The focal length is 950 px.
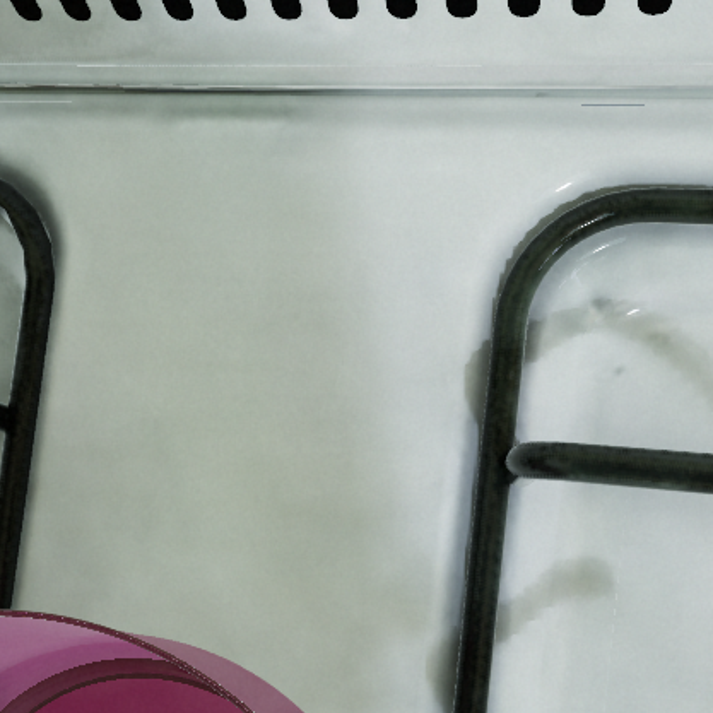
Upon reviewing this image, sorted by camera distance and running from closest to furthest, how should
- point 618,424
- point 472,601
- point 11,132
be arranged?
point 472,601 < point 618,424 < point 11,132

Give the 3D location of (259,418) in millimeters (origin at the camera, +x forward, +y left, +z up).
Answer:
(201, 21, -13)

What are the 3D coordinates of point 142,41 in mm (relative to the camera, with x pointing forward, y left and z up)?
(200, 43, 62)

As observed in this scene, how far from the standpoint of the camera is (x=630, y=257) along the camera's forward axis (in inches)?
7.95

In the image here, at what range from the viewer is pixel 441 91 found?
0.205m

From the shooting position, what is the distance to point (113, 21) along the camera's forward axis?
0.645 ft

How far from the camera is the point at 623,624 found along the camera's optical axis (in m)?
0.198

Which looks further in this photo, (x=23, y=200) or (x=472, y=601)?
(x=23, y=200)

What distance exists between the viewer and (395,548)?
0.189m

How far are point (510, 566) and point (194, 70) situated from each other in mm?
124

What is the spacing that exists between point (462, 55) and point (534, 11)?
0.055 ft

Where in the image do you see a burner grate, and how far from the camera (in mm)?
(705, 476), 151 mm

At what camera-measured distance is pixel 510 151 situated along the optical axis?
199 mm

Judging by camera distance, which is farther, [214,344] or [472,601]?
[214,344]

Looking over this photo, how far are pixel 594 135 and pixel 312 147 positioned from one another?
0.058 metres

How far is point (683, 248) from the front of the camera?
0.198 metres

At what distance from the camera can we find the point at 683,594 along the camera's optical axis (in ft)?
0.646

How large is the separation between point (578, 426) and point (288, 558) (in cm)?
6.9
